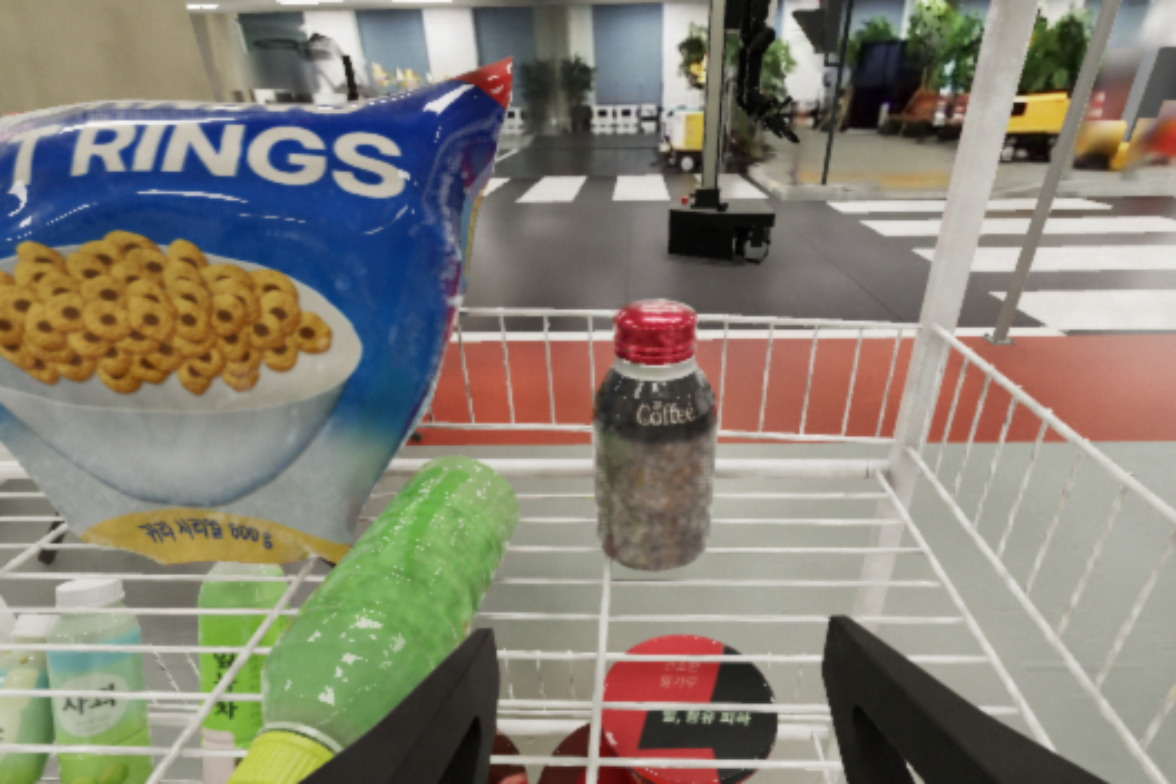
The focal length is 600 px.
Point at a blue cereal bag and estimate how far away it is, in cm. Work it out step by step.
Pixel: (165, 379)
Opposite edges: (202, 102), (252, 563)
Span in pixels = sqrt((252 - 202)^2 + (563 - 102)^2) = 464 px
Physical span ≈ 21.4 cm
Distance = focal length * physical span / span in pixels = 600 * 21.4 / 464 = 27.7 cm
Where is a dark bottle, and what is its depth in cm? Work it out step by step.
Pixel: (651, 524)
Opposite edges: (654, 299), (654, 571)
Span in pixels = 571 - 299 = 272 px
Physical span ≈ 13.3 cm
Distance = focal length * physical span / span in pixels = 600 * 13.3 / 272 = 29.3 cm
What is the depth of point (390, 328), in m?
0.260
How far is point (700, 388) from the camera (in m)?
0.272
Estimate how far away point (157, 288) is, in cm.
26.1
